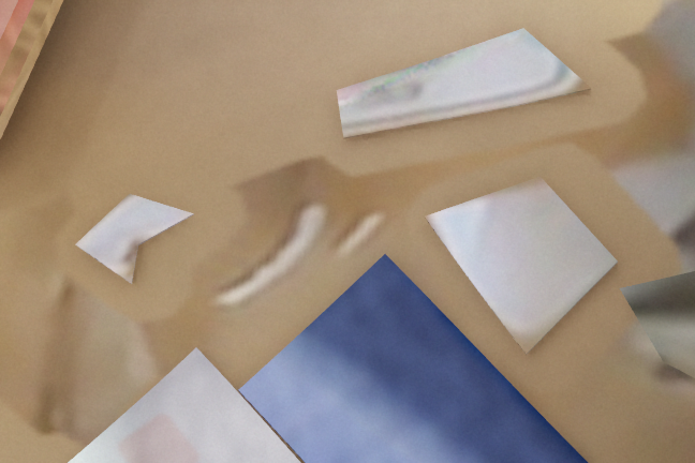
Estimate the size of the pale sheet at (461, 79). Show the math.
Real size ≈ 7.3 cm
Opposite edges: (338, 107), (557, 58)
Size in the image = √((557 - 338)² + (107 - 58)²) = 224 px
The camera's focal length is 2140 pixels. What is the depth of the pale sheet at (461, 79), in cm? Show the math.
Depth = focal length × real size / size in the image = 2140 × 7.3 / 224 = 69.7 cm
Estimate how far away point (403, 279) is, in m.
0.662
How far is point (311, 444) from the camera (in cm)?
63.9
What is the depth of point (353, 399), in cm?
64.5
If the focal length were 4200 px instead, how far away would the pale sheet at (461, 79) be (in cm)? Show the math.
Depth = focal length × real size / size in the image = 4200 × 7.3 / 224 = 136.9 cm
